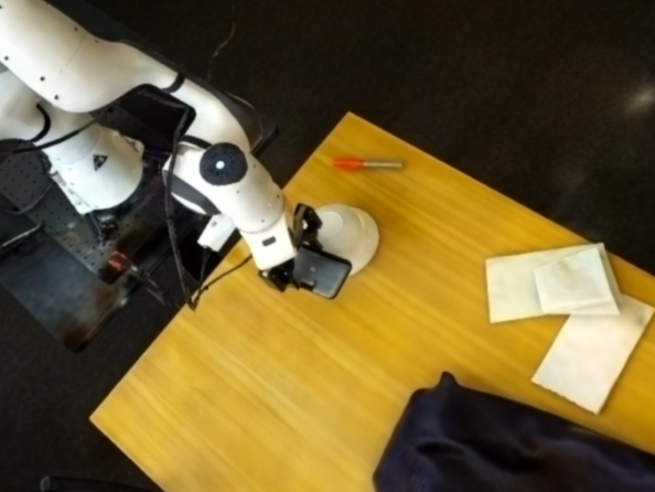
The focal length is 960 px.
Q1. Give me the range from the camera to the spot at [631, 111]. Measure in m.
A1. 2.5 m

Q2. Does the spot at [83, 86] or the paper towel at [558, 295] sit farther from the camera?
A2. the paper towel at [558, 295]

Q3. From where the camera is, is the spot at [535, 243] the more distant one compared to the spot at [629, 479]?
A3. yes

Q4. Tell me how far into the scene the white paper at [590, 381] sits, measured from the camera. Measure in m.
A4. 1.5 m

